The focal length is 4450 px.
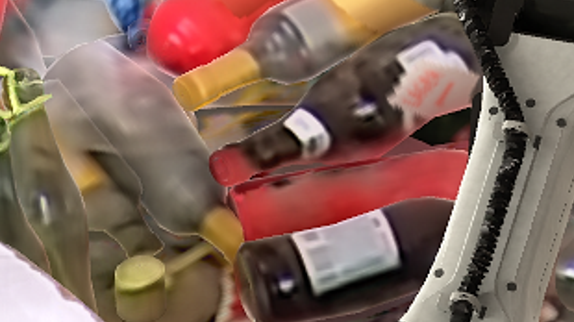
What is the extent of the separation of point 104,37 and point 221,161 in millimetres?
173

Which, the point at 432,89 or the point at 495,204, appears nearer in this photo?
the point at 495,204

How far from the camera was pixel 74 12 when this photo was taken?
11.227 feet

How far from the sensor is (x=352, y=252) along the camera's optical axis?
320.9cm

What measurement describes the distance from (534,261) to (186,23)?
4.127 ft

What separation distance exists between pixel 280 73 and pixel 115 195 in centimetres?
15.8

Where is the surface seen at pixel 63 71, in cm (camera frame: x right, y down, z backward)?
(-16.6, -6.7, -331.0)

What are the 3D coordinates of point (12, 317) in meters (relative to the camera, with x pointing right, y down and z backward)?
(-0.177, 0.101, -2.863)

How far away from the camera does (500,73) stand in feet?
7.050

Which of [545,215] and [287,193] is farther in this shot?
[287,193]

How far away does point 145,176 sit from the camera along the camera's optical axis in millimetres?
3297

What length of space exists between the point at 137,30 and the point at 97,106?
0.302 ft

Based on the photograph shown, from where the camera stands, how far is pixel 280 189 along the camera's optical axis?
327.7 cm

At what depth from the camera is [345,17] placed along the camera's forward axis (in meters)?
3.330

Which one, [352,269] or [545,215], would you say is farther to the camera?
[352,269]

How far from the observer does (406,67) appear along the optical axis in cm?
332.4

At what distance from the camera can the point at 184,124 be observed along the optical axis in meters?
3.311
